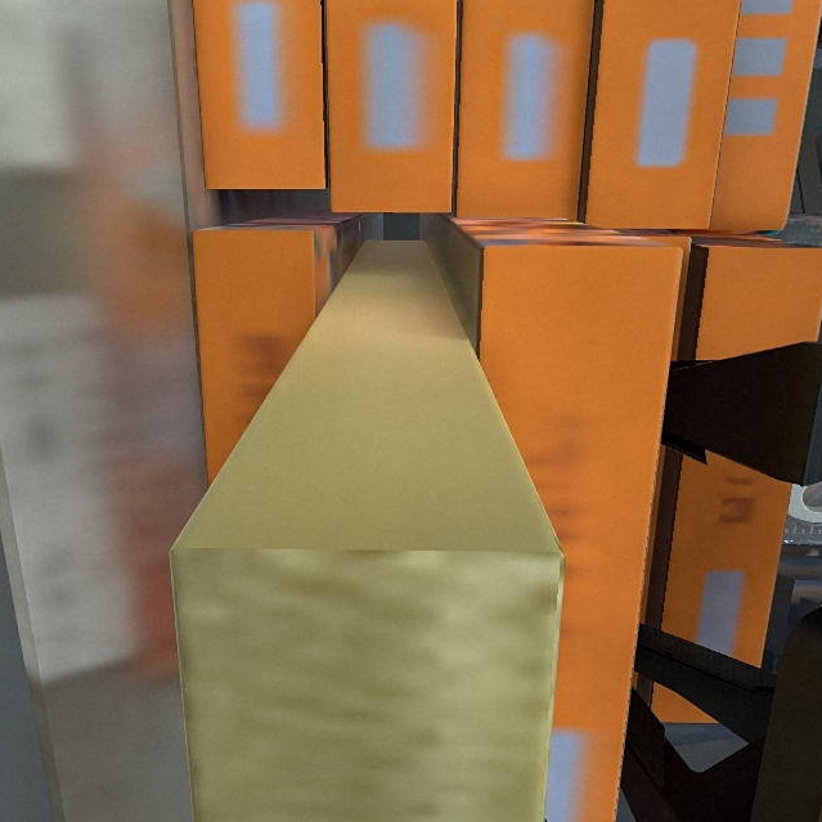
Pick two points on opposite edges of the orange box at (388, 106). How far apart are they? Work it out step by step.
Actual size ≈ 3.0 cm
Edges: (327, 106), (456, 106)
Size in pixels = 456 - 327 = 129 px
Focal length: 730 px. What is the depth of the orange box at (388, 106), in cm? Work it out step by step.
Distance from the camera = focal length · actual size / size in pixels = 730 · 3.0 / 129 = 17.0 cm
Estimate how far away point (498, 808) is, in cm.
5.2
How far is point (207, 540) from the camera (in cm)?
4.8
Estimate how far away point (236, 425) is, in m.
0.179
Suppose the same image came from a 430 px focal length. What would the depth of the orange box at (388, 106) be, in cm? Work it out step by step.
Distance from the camera = focal length · actual size / size in pixels = 430 · 3.0 / 129 = 10.0 cm
